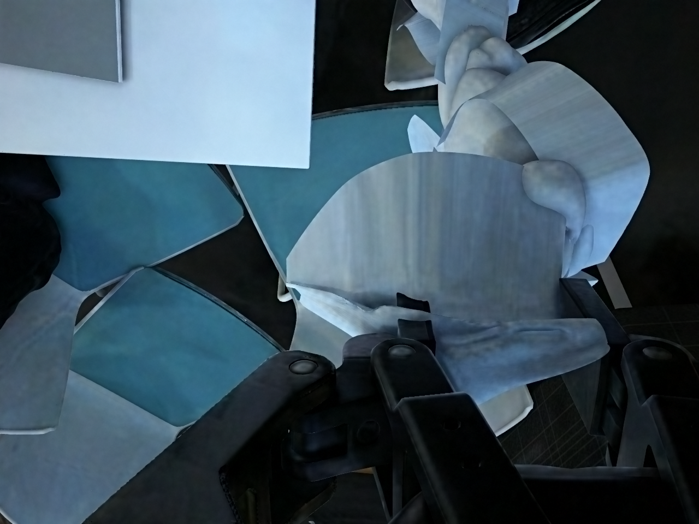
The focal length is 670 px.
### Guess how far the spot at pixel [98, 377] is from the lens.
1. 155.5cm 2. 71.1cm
1. 155.5cm

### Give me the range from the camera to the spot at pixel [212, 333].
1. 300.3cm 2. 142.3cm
2. 142.3cm

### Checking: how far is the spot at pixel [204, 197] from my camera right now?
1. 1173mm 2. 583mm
1. 1173mm

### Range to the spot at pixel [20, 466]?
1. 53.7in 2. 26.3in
1. 53.7in

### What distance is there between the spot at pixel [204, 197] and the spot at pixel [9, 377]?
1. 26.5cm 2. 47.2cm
2. 47.2cm

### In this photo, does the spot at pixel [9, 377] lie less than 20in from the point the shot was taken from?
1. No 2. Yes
1. No

